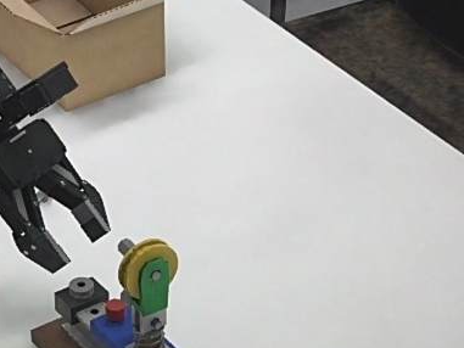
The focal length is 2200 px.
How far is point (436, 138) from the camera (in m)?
2.40
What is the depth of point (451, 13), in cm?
317.6
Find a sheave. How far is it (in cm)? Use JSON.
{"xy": [129, 268], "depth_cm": 194.2}
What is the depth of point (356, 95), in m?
2.48
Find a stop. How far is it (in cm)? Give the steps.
Pixel: (72, 298)
Edge pixels: (58, 313), (99, 282)
Apparent span = √((99 - 58)² + (313 - 282)²) = 51 px
Actual span ≈ 5.0 cm
Depth = focal length × actual span / apparent span = 2200 × 5.0 / 51 = 215.7 cm
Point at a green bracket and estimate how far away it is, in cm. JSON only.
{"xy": [155, 296], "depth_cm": 197.1}
